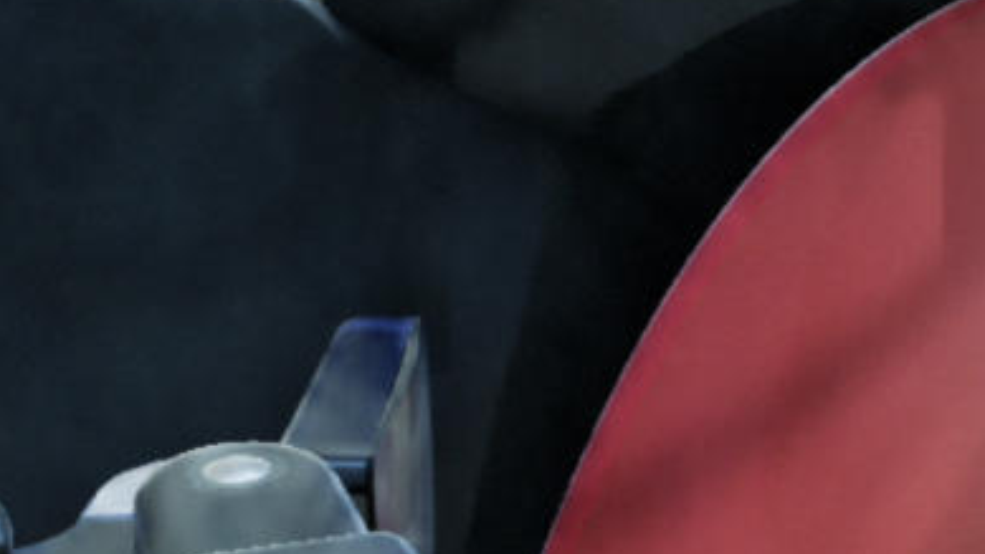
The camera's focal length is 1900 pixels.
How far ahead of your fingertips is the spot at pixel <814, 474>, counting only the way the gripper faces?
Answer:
approximately 0.012 m
